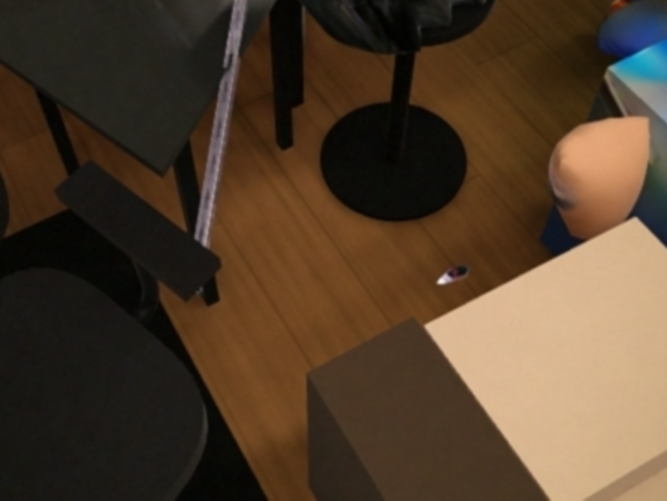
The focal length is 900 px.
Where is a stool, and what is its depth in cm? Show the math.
Position in the image: (373, 159)
Endpoints: (324, 180), (442, 119)
Size in the image = √((442 − 324)² + (180 − 119)²) = 133 px
Real size ≈ 33.1 cm
Depth = focal length × real size ÷ size in the image = 900 × 33.1 ÷ 133 = 224.0 cm
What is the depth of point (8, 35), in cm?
154.2
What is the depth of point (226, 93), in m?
1.443
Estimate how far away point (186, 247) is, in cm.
120.8
